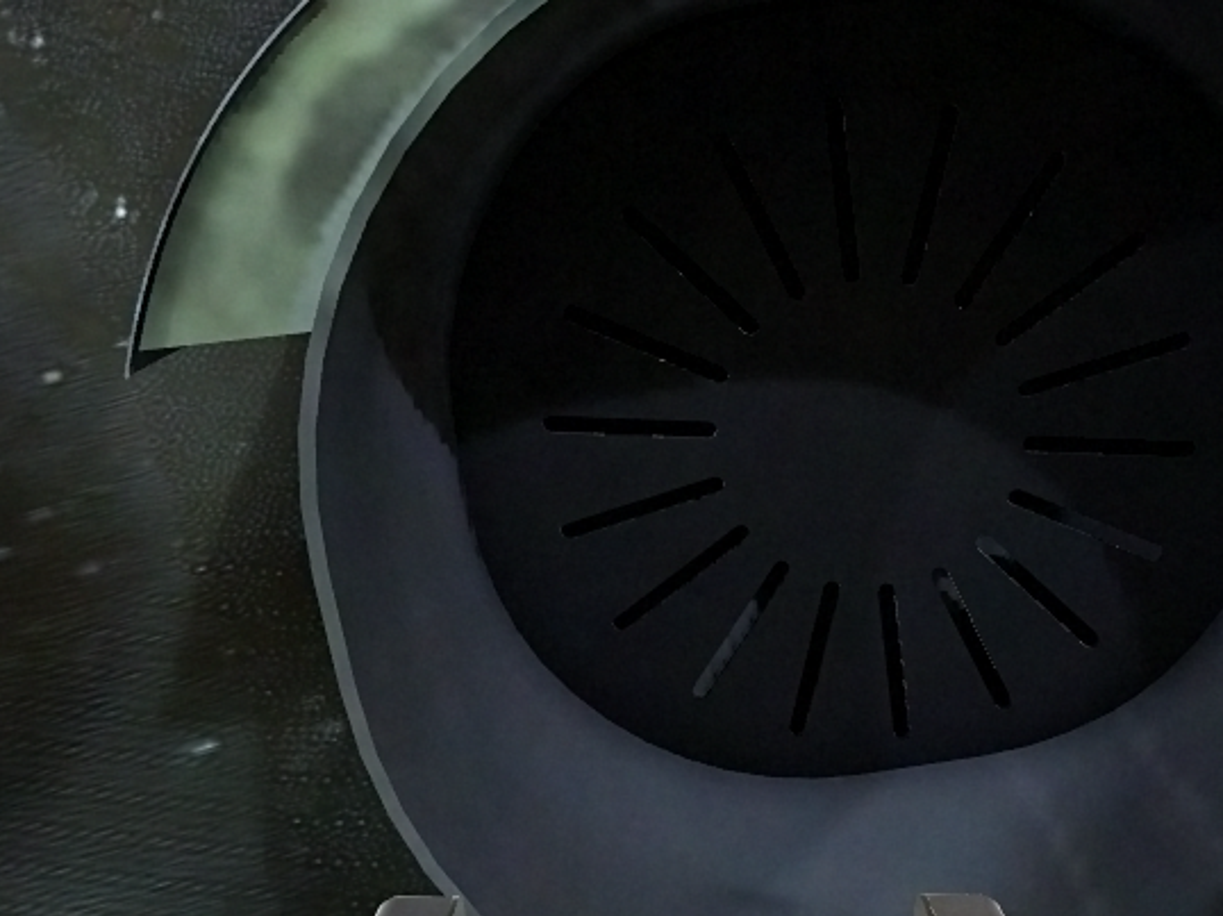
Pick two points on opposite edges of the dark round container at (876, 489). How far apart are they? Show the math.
Real span ~ 17.6 cm
Opposite edges: (822, 9), (921, 765)
Apparent span = sqrt((921 - 822)**2 + (765 - 9)**2) = 762 px
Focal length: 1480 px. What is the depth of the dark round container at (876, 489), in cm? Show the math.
Depth = focal length * real span / apparent span = 1480 * 17.6 / 762 = 34.2 cm
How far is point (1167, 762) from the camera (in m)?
0.322
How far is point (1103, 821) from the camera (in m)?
0.313
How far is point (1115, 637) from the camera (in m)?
0.351
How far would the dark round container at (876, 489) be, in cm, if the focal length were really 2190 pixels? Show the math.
Depth = focal length * real span / apparent span = 2190 * 17.6 / 762 = 50.6 cm
